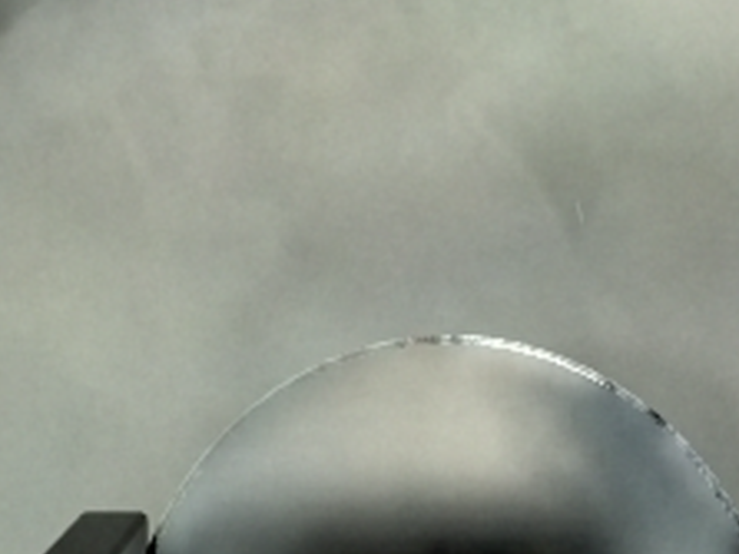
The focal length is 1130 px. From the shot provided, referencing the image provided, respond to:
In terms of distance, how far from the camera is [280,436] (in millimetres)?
115

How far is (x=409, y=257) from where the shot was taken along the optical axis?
196 mm

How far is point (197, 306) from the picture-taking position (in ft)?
0.639

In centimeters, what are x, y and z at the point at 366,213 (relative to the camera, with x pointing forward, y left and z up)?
(19.8, 0.0, 1.1)

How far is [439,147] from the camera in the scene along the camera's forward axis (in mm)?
201

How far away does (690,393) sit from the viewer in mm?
186

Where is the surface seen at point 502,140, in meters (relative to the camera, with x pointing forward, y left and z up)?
(0.201, -0.024, 0.025)

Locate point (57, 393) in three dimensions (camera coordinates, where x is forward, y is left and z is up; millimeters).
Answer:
(192, 52, -19)

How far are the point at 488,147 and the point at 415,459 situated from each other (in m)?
0.098

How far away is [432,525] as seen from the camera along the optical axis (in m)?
0.112

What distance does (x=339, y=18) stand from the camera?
210 mm

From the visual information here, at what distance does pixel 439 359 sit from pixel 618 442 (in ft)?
0.064

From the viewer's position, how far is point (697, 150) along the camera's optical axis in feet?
0.652

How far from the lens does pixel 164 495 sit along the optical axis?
18.6 centimetres
